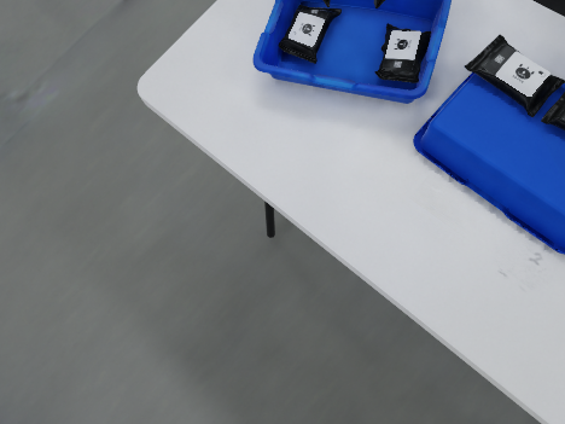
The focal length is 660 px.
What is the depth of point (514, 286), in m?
1.04
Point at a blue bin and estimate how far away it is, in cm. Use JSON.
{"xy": [559, 195], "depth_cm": 100.2}
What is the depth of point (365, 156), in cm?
117.9
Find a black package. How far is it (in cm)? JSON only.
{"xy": [310, 21], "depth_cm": 127.6}
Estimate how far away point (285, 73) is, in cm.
119.0
